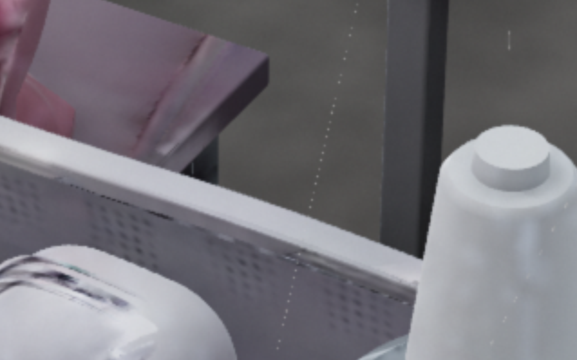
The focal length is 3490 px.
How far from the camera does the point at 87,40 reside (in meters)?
2.274

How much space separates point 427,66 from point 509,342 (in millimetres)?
1097

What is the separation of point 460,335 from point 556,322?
0.112 feet

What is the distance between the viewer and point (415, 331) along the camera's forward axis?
125.9 centimetres

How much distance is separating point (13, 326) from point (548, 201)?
1.003 ft

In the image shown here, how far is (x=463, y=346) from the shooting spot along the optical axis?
1.237m

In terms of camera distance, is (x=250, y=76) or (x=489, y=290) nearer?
(x=489, y=290)

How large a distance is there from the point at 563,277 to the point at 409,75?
1107 millimetres

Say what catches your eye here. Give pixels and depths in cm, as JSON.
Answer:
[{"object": "thread cone", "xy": [492, 248], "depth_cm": 121.3}]

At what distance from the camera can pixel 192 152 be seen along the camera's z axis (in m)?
2.205

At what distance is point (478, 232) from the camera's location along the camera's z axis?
1.212 meters

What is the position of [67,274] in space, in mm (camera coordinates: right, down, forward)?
(-92, 39, 1448)

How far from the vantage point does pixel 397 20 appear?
2.310 metres

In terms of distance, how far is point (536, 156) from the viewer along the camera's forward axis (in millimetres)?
1214

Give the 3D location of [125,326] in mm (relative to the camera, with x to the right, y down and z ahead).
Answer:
(-67, 60, 1427)

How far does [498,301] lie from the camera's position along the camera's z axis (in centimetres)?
122.3
